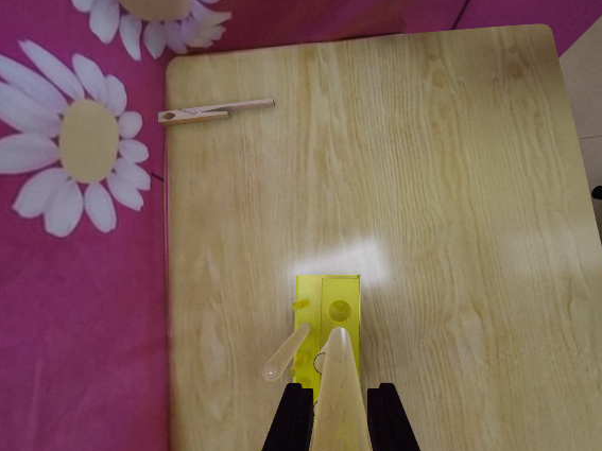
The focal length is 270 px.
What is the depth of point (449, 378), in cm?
34.3
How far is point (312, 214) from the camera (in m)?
0.38
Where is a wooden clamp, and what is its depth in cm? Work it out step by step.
Position in the image: (222, 114)
Endpoints: (158, 119), (274, 105)
Apparent size = √((274 − 158)² + (119 − 105)²) = 117 px
Actual size ≈ 16.6 cm
Depth = focal length × actual size ÷ apparent size = 270 × 16.6 ÷ 117 = 38.3 cm
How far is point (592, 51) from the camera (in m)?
1.24
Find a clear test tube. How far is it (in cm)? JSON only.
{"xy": [334, 438], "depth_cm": 5.4}
